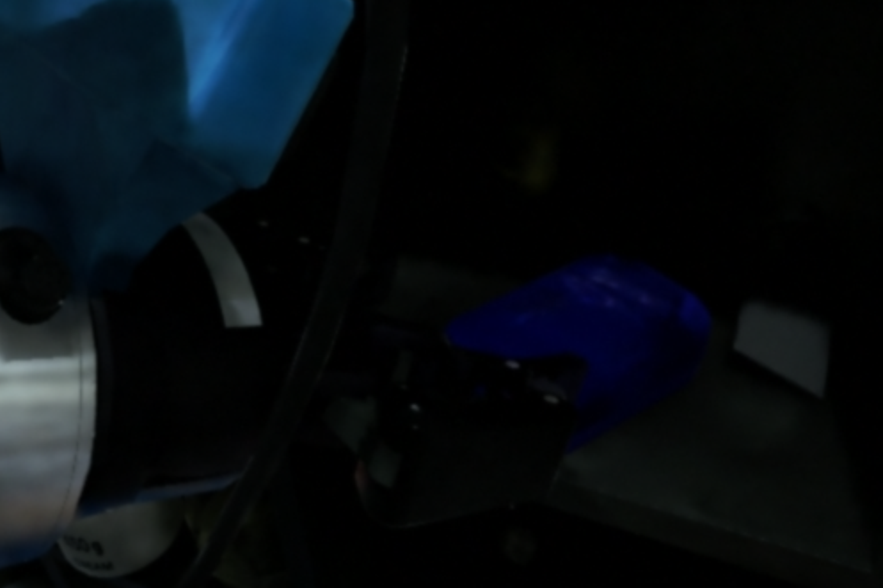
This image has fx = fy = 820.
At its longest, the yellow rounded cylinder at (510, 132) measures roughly 74 mm.
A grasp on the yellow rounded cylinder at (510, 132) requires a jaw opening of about 41 mm.
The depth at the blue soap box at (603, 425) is 325 mm.
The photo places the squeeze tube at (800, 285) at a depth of 359 mm.
